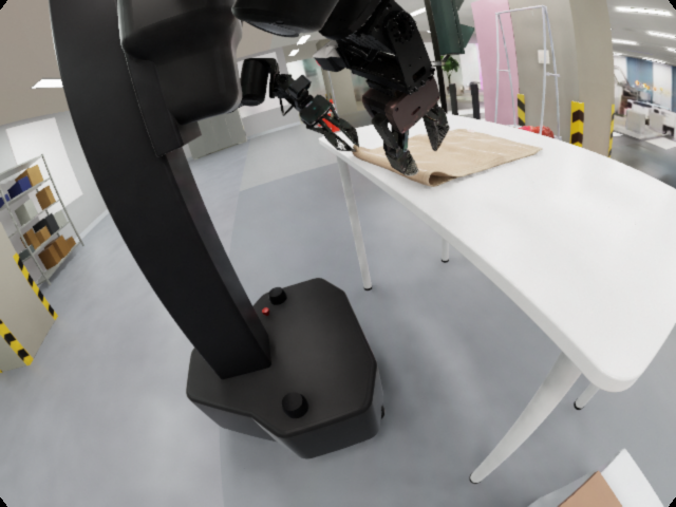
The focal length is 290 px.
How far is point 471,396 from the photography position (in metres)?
0.86

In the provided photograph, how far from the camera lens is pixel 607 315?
0.18 meters

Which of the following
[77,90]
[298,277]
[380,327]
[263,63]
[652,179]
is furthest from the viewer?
[298,277]

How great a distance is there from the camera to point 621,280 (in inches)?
8.10

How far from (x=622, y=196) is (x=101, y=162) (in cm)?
99.1

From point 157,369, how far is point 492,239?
1.59 metres

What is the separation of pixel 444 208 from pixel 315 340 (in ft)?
2.00

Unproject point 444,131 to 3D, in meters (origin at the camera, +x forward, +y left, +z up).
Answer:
(0.391, -0.162, 0.186)

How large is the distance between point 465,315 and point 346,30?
1238 mm

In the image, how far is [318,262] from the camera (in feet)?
5.83

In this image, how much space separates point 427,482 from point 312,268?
1.31 m

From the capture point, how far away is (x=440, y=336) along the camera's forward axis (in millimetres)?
1128

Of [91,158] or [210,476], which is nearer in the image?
[91,158]

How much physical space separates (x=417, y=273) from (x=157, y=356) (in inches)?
59.79

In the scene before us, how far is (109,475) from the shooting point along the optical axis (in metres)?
0.69

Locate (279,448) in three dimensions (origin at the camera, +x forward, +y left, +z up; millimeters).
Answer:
(842, 208, -691)

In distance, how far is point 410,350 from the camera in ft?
3.63

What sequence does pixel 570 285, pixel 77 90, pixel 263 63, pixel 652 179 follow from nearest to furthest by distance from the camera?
1. pixel 570 285
2. pixel 77 90
3. pixel 652 179
4. pixel 263 63

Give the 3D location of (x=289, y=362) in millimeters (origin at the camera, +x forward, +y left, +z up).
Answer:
(805, 143, -326)

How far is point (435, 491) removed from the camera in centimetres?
62.0

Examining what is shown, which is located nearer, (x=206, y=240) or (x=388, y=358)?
(x=206, y=240)

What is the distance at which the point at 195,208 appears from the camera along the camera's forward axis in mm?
584
